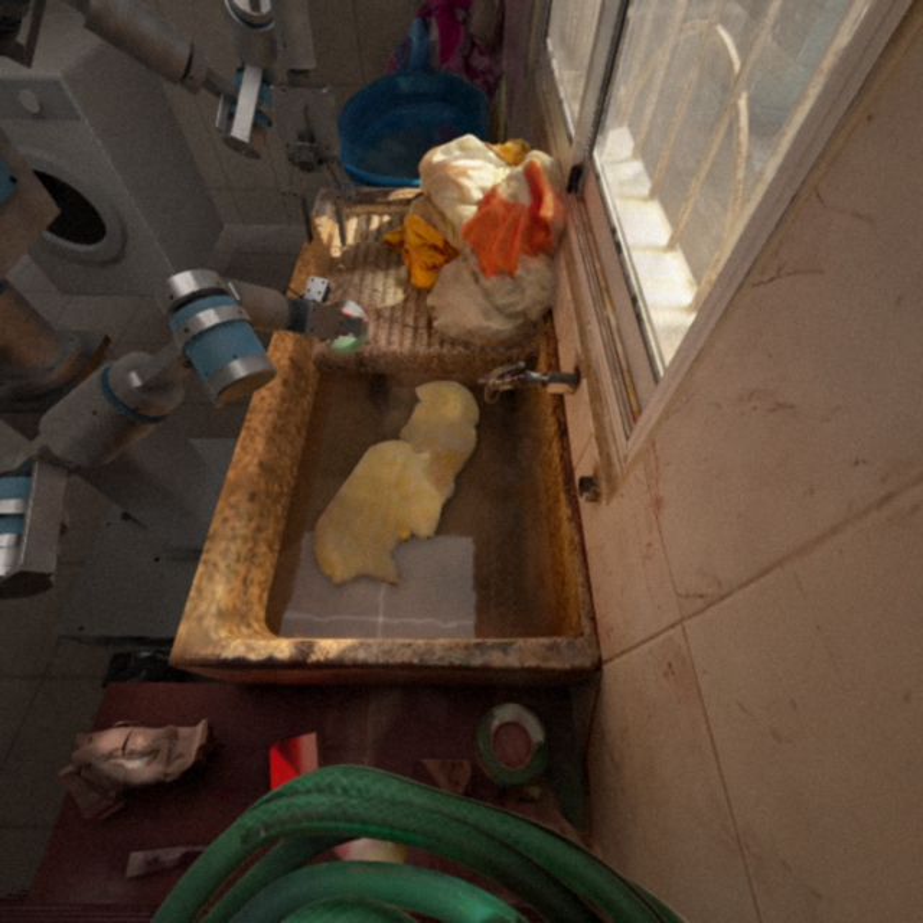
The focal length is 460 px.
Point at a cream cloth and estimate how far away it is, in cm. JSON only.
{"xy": [528, 293], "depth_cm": 81.2}
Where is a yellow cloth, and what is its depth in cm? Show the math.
Location: (371, 495)
Endpoints: (335, 585), (426, 455)
Span in pixels = √((426 - 335)² + (585 - 455)²) = 159 px
True span ≈ 26.1 cm
Distance = focal length · true span / span in pixels = 460 · 26.1 / 159 = 75.5 cm
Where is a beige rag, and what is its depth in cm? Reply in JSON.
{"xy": [129, 763], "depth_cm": 56.5}
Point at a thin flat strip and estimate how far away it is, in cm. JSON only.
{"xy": [149, 864], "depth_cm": 56.7}
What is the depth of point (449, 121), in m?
1.508
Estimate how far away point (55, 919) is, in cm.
50.1
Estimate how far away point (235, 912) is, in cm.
26.0
